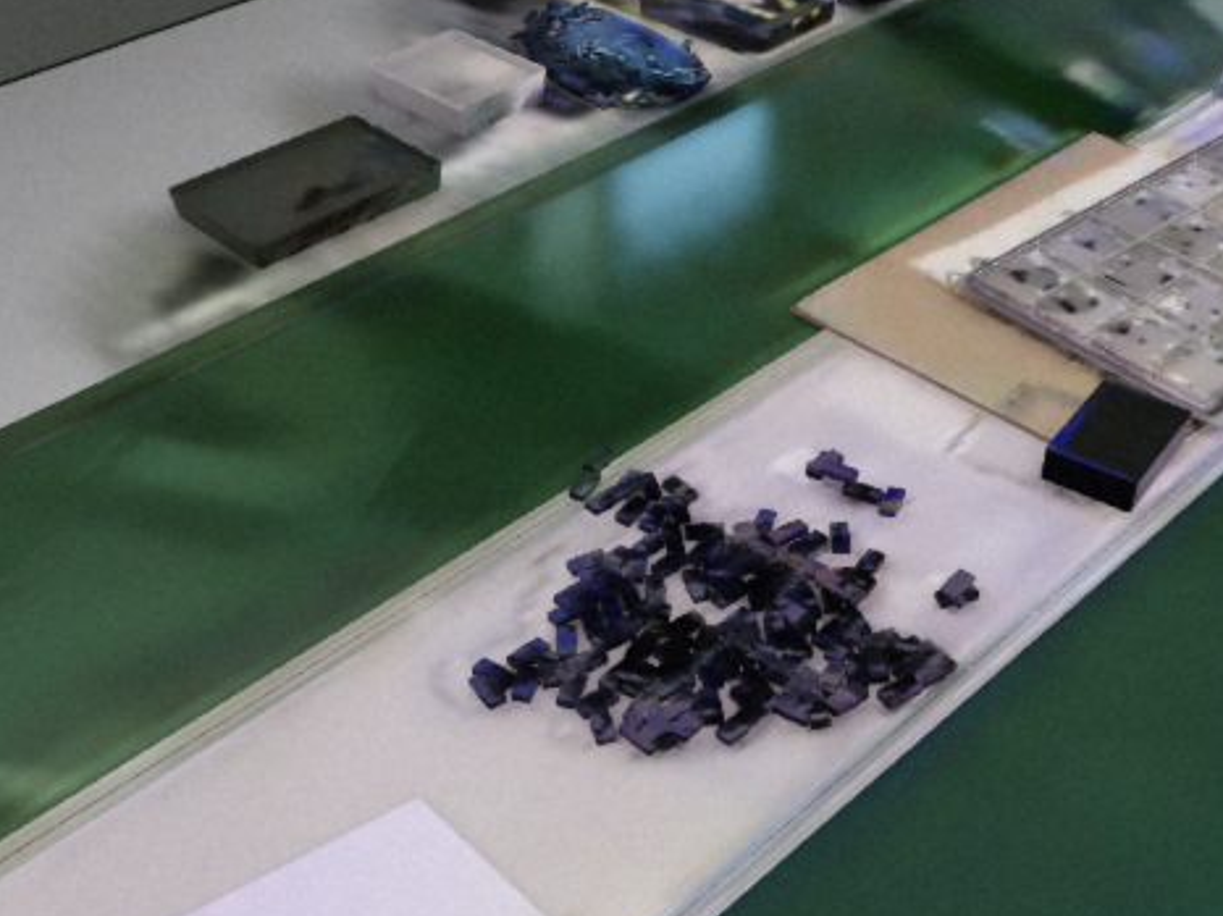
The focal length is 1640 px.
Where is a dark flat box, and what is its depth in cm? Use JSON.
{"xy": [287, 206], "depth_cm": 172.5}
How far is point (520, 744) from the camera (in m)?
1.18
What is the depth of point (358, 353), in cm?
156.4
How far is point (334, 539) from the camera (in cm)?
135.6
